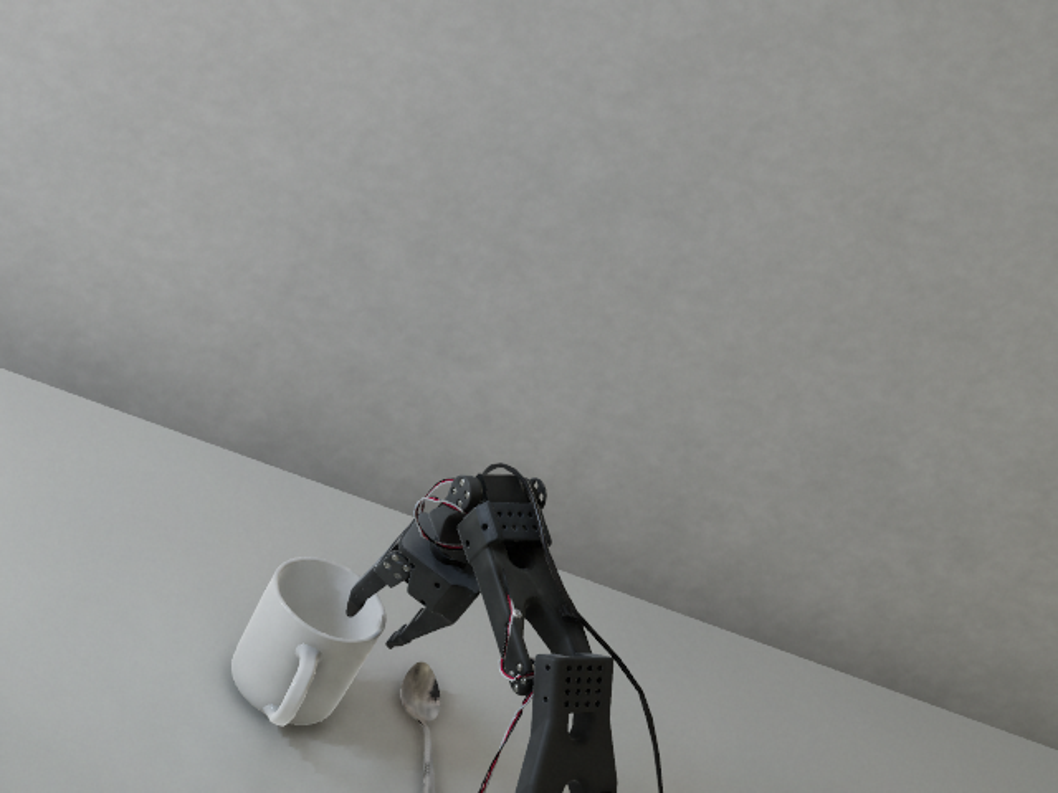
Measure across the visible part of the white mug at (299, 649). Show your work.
Real span ≈ 11.8 cm
Endpoints: (261, 711), (349, 568)
Span in the image = √((349 - 261)² + (711 - 568)²) = 168 px
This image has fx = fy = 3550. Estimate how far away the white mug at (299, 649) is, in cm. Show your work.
Distance from the camera = focal length · real span / span in the image = 3550 · 11.8 / 168 = 249.3 cm
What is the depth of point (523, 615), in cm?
229.6
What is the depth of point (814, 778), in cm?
270.6
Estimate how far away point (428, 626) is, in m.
2.42
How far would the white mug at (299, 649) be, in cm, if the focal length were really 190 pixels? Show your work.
Distance from the camera = focal length · real span / span in the image = 190 · 11.8 / 168 = 13.3 cm
